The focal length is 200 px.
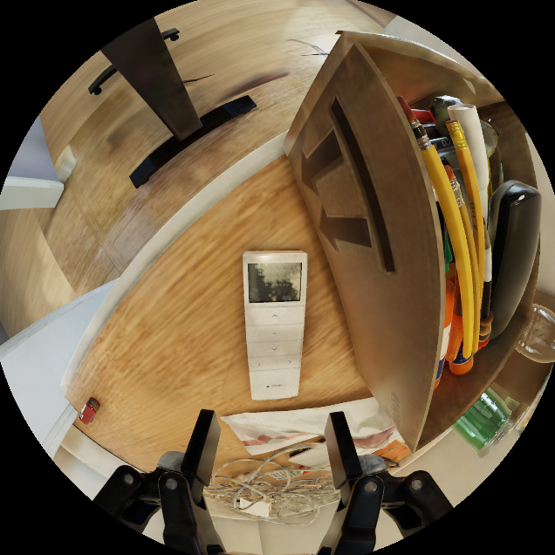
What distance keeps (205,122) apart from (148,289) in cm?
80.3

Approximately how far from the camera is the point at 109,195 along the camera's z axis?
68.4cm

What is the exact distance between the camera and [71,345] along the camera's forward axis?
21.7 cm

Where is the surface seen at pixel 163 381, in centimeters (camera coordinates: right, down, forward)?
(-11.2, 10.2, 15.5)

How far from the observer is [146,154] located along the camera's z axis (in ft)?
2.197

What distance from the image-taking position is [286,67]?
24.74 inches

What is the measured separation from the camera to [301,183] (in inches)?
4.71

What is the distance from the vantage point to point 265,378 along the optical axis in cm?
14.9

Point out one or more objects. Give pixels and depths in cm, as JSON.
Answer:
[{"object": "long yellow pencil", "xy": [433, 161], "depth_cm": 4.5}, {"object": "tangled whitish cables", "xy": [310, 444], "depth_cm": 19.7}, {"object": "white remote control", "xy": [270, 283], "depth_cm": 12.9}]

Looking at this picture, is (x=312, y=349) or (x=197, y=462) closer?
(x=197, y=462)

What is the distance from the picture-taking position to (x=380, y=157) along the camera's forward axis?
4.1 cm

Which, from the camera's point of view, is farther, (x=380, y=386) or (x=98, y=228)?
(x=98, y=228)

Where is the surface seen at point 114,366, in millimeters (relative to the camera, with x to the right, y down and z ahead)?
(-170, 93, 144)

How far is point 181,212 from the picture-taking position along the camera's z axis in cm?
12.7

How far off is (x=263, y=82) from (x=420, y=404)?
1186mm

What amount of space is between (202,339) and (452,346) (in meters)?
0.195

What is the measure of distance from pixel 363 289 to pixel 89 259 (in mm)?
1250

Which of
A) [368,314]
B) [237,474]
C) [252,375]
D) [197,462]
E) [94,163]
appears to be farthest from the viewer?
[94,163]
